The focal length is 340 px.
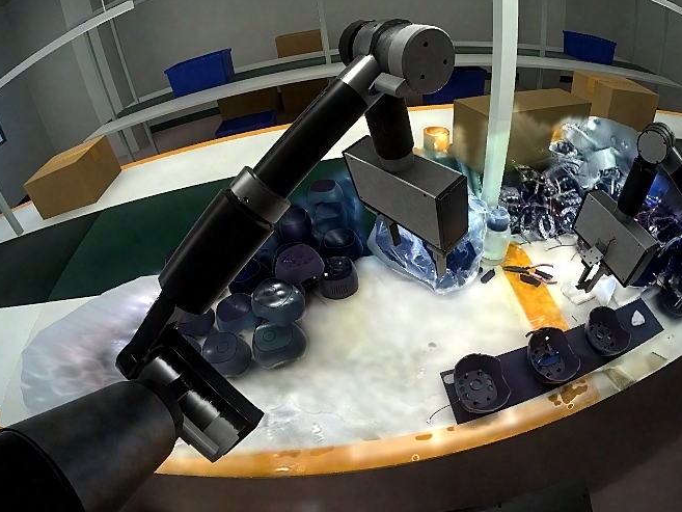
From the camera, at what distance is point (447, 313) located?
2.039 ft

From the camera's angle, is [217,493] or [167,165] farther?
[167,165]

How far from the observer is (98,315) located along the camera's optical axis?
62.1 cm

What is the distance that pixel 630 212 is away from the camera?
0.369m

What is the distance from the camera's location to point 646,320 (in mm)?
500

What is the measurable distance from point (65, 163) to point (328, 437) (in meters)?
1.528

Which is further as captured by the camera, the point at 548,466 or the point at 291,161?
the point at 548,466

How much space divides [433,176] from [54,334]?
0.880 m

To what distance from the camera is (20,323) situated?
2.376 feet

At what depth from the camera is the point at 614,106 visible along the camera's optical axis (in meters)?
1.078

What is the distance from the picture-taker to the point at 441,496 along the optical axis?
3.007 ft

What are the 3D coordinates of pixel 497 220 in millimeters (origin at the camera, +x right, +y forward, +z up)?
(326, 644, 72)

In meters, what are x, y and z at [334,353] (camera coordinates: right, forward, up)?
(-0.011, 0.591, -0.177)

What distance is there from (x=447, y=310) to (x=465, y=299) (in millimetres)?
46

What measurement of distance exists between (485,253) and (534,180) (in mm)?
285

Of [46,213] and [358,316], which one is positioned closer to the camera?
[358,316]

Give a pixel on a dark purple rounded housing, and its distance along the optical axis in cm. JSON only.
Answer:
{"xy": [295, 258], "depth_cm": 67.1}

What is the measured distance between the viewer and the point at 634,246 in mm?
367
